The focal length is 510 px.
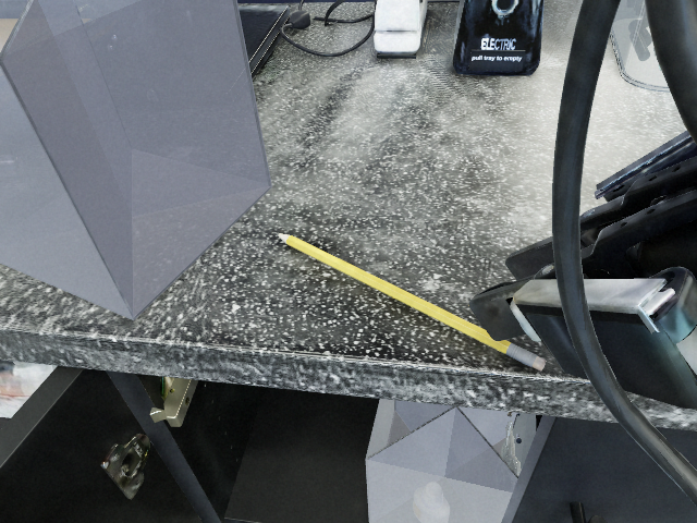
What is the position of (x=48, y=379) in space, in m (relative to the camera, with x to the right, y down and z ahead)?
(-0.191, 0.075, 0.322)

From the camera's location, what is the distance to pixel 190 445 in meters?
0.486

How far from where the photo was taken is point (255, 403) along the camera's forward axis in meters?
0.678

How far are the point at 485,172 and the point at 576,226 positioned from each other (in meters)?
0.305

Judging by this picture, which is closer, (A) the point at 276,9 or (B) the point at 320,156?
(B) the point at 320,156

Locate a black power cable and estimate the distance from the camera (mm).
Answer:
[296, 20], 642 mm

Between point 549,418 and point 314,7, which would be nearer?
point 549,418

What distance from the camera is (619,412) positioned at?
0.116 meters

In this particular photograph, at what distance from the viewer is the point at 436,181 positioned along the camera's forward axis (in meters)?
0.391

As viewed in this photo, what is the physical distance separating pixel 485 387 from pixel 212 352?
15.2 cm

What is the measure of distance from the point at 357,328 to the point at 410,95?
30.1 cm

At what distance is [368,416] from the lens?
2.189 ft

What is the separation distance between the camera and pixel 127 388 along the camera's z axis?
402 millimetres

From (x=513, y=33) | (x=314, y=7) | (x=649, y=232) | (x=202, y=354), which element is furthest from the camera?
(x=314, y=7)

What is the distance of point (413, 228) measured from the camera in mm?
351

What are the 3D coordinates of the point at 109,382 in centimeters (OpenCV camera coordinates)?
(-16.7, 8.5, 35.3)

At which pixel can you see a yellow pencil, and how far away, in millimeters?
(436,311), 285 millimeters

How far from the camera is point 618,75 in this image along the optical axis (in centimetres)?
51.0

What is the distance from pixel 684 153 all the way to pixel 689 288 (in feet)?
0.337

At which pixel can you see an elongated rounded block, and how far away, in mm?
(405, 16), 543 mm
